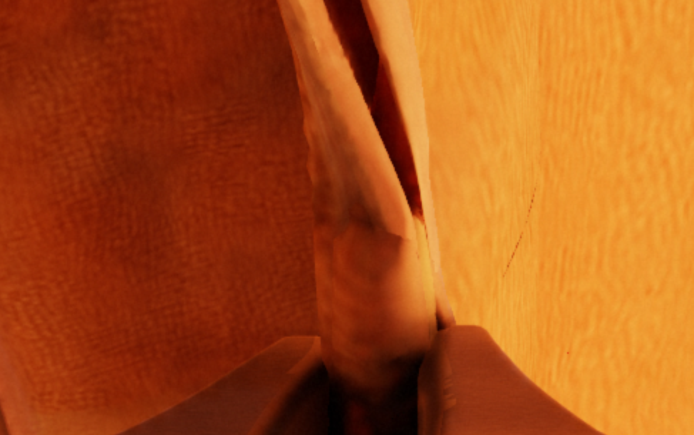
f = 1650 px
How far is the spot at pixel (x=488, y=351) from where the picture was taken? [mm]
133 mm
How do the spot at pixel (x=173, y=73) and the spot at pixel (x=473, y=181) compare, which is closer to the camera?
the spot at pixel (x=473, y=181)
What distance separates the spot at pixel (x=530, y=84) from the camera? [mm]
171 mm
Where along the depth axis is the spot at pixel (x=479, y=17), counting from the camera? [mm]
155 mm
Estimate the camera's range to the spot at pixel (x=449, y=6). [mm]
149 mm
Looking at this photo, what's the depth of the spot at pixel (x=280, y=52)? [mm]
237 mm
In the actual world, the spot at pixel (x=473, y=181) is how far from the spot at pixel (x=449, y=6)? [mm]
17 mm
